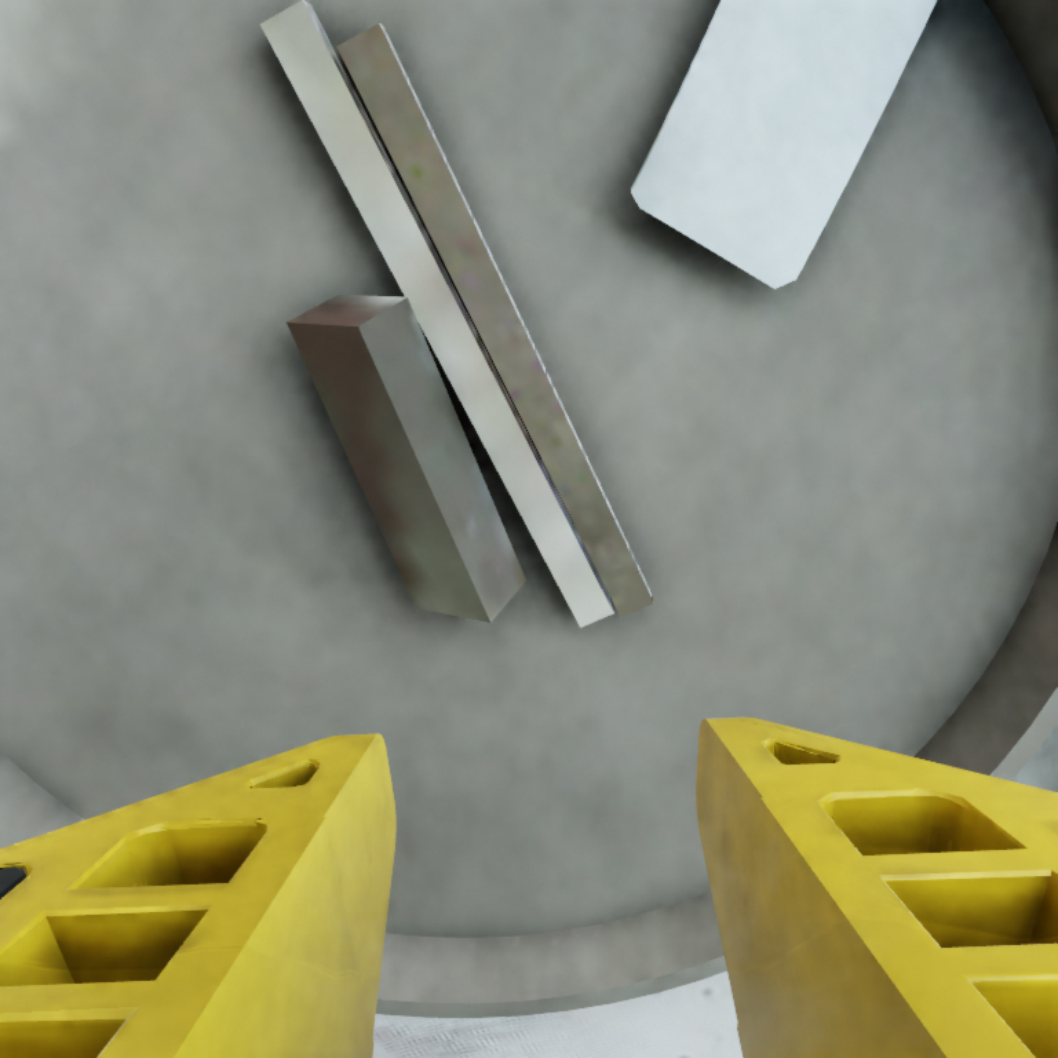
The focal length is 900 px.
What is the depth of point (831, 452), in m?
0.17
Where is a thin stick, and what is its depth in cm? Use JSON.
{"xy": [594, 509], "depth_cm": 16.1}
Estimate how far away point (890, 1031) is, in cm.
4.8
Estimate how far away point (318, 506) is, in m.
0.17
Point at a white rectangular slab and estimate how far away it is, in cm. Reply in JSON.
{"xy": [795, 91], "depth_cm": 13.2}
